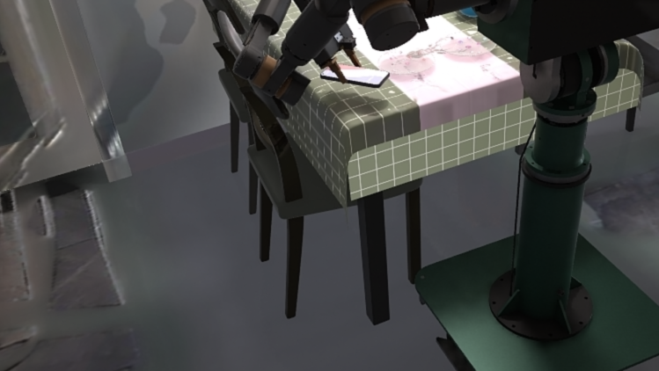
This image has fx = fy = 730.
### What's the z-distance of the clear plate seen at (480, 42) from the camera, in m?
1.93 metres.

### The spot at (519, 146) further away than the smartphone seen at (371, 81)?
Yep.

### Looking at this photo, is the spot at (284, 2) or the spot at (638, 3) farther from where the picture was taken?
The spot at (284, 2).

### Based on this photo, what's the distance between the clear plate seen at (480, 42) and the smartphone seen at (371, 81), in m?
0.40 metres.

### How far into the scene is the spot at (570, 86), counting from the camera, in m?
1.39 metres.

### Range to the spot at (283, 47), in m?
1.39 metres.

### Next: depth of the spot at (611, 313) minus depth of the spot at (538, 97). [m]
0.36 metres.

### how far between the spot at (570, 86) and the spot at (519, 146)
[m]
1.36 metres.

